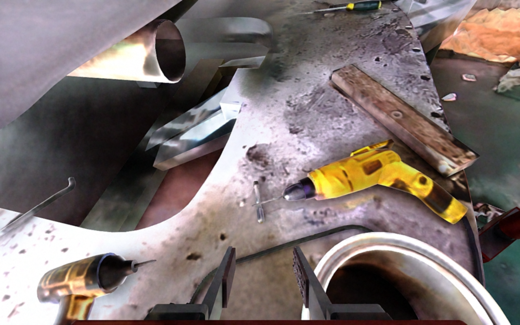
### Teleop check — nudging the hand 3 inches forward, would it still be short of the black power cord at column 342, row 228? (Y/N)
Y

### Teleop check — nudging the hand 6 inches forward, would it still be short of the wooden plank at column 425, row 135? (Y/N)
Y

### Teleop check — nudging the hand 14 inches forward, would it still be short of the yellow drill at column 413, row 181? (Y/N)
N

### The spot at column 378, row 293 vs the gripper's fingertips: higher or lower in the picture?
lower

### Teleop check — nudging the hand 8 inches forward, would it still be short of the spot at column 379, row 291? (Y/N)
N

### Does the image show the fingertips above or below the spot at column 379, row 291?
above

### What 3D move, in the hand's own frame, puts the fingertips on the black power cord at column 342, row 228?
5.4 inches to the right, 1.2 inches down, 7.2 inches forward

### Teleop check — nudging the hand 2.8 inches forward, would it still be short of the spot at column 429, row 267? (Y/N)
N

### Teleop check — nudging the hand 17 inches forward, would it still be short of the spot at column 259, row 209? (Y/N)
N

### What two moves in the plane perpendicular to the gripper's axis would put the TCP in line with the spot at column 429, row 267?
7.0 inches to the right, 1.1 inches down

